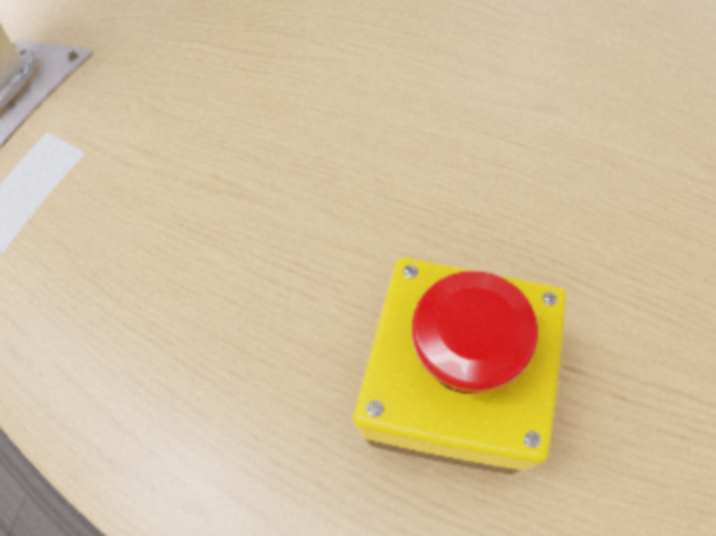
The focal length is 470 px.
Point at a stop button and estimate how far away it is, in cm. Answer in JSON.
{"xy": [437, 368], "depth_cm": 13.6}
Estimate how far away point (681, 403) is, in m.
0.208
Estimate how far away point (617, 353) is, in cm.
22.3
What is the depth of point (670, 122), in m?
0.307
